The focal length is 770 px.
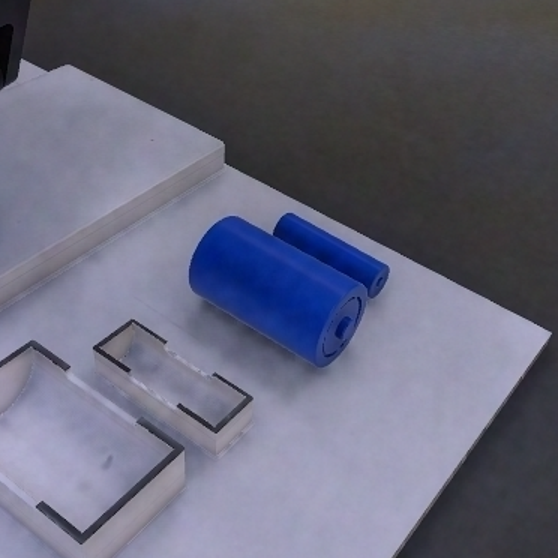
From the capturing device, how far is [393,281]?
315 mm

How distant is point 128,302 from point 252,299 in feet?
0.182

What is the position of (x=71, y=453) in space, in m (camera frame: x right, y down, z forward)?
(-0.064, 0.054, 0.242)

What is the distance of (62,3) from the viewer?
50.2 centimetres

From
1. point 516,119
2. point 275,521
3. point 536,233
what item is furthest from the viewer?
point 516,119

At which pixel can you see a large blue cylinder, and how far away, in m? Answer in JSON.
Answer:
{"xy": [306, 324], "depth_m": 0.258}

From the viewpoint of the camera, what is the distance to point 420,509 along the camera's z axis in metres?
0.236

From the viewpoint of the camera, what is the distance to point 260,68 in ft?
1.503

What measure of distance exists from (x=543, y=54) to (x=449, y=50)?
0.212ft

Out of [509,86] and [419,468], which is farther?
[509,86]

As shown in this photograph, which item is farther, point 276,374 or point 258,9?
point 258,9

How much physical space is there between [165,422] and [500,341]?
13.0 centimetres

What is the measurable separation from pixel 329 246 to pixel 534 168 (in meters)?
0.154

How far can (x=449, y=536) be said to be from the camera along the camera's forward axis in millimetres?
237

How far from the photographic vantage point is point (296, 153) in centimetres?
39.3

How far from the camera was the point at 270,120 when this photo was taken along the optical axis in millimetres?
415

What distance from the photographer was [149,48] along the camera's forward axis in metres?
0.465

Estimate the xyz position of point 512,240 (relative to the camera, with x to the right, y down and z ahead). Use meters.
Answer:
(0.108, -0.018, 0.352)
